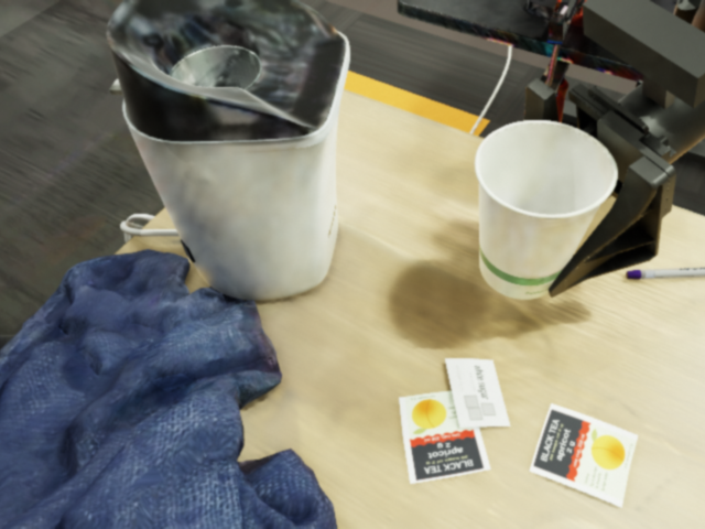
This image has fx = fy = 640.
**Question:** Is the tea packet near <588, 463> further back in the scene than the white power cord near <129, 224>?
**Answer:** nope

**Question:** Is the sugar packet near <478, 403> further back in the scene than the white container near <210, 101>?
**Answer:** yep

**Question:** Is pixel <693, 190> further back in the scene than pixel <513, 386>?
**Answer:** yep

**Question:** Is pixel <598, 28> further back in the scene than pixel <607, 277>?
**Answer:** nope

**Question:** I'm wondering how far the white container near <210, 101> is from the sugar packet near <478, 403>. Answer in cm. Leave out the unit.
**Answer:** 28.4

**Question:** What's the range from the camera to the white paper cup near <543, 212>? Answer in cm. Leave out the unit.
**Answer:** 48.1

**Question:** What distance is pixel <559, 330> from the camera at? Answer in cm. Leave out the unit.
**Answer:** 51.5

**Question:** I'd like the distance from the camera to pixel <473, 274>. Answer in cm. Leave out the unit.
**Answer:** 55.6

